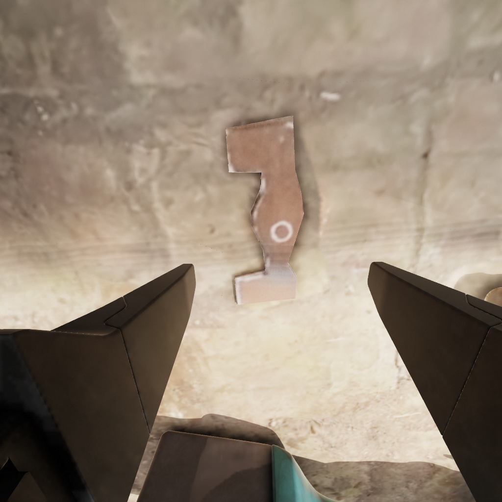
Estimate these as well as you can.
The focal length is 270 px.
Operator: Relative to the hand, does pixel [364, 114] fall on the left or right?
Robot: Right!
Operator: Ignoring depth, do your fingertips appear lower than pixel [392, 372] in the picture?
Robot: No.
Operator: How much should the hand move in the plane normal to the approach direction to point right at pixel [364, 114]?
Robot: To line the gripper up with pixel [364, 114] in its own frame, it should move 4.8cm to the right and 6.1cm up.
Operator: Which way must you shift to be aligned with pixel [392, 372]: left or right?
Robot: Right, I think.
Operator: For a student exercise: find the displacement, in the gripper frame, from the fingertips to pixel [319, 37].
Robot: 2.0cm to the right, 9.5cm up and 6.6cm forward to get there.
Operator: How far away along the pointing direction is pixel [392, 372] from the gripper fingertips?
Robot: Something like 5.7cm.
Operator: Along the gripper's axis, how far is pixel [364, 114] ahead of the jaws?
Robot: Approximately 6.9cm.
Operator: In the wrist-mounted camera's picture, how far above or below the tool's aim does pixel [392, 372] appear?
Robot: It's 11.9cm down.
